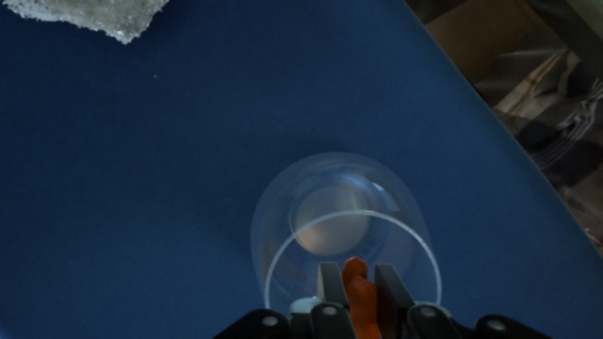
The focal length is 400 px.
camera range to pixel (23, 268): 26.1 centimeters
camera range to pixel (189, 188): 25.3 centimeters
camera range to pixel (448, 195): 25.7 centimeters
camera range to pixel (526, 45): 105.6 centimeters
camera range to pixel (320, 43): 23.9 centimeters
